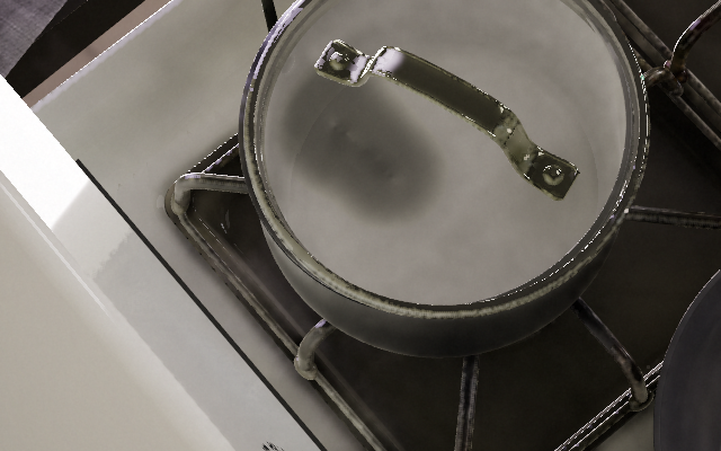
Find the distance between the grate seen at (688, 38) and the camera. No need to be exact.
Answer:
1.2 m
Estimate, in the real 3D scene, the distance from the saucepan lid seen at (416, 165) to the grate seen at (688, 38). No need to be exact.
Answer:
0.2 m
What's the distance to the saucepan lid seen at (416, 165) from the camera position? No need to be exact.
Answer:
1.1 m
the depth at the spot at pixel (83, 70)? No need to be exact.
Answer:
1.3 m
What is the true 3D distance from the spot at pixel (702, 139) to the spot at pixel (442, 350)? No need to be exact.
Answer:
0.2 m
